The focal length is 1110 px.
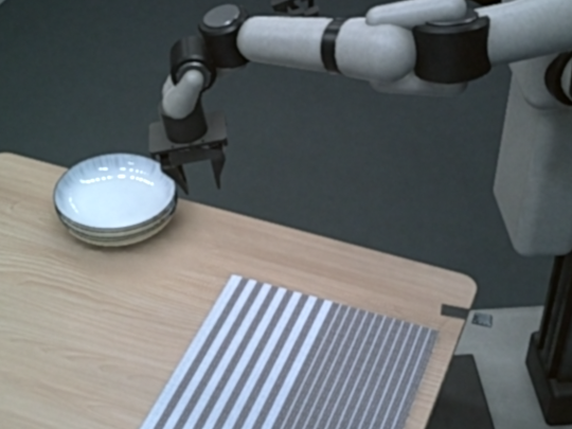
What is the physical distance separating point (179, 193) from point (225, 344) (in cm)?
131.9

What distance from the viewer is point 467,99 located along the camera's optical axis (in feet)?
10.119

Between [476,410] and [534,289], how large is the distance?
599mm

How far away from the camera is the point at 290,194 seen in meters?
2.767

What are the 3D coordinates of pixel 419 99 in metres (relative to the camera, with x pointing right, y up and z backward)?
(0.371, 0.319, -3.083)

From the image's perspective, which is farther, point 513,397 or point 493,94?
point 493,94

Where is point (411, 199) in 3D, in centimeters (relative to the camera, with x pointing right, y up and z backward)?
(31.0, 3.7, -275.5)

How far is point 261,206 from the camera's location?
2732 mm

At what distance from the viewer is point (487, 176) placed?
9.273 ft

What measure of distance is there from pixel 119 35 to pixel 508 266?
4.662 feet

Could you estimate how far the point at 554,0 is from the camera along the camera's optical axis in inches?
49.52

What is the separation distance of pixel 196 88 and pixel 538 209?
22.11 inches

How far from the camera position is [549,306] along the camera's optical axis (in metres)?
1.924

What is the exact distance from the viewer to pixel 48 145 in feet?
9.552

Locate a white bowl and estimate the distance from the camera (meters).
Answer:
[100, 181], 1.698 meters

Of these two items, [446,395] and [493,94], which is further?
[493,94]

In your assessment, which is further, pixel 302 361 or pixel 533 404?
pixel 533 404

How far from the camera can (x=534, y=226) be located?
1.644m
